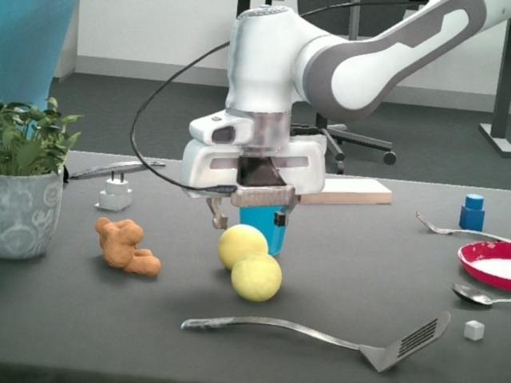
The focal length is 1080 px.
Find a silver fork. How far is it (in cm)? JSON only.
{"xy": [429, 225], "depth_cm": 178.3}
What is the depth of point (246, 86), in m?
1.390
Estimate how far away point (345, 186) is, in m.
1.933
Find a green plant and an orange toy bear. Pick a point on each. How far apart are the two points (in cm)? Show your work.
Green plant: at (37, 204), depth ≈ 143.6 cm
Orange toy bear: at (115, 250), depth ≈ 143.1 cm
Difference across the image ≈ 12.0 cm
Depth difference = 143.6 - 143.1 = 0.5 cm
Distance = √(difference across the image² + depth difference²) = √(12.0² + 0.5²) = 12.0 cm
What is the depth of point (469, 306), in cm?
145.7
